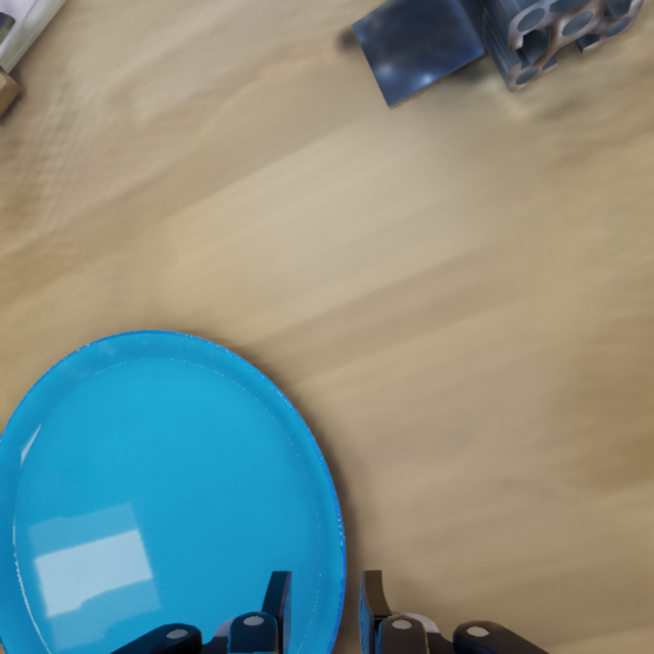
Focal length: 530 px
Would you say the spot at pixel column 319, row 479 lies more than 50 cm from where the camera is?
Options: Yes | No
Answer: No
Who's farther from the camera here, the spot at pixel column 291, row 504 or the spot at pixel column 3, row 607?
Options: the spot at pixel column 3, row 607 | the spot at pixel column 291, row 504
Answer: the spot at pixel column 3, row 607
whether the spot at pixel column 159, row 391 is farther from the viewer than the spot at pixel column 148, row 652
Options: No | Yes
Answer: Yes
distance camera the spot at pixel column 83, row 541
Options: 11.1 cm | 24.0 cm | 51.7 cm
Answer: 24.0 cm
